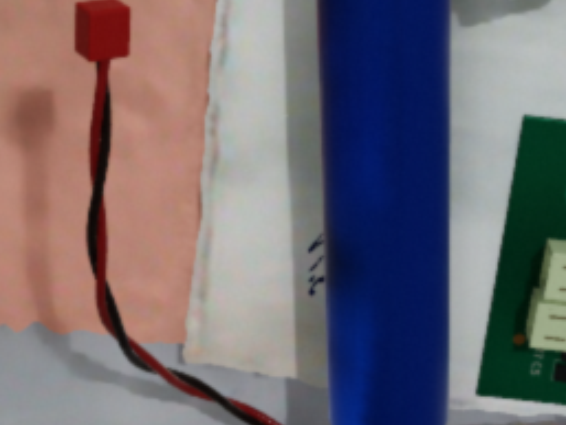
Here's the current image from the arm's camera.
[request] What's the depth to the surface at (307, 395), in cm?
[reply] 22.7
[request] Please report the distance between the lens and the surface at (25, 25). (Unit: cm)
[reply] 20.2
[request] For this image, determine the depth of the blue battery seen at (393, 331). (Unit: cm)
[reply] 19.6
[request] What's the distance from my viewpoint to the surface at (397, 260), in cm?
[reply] 19.2
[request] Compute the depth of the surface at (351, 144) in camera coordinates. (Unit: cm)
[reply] 18.7
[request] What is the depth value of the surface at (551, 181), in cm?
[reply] 20.4
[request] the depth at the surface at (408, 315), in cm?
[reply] 19.6
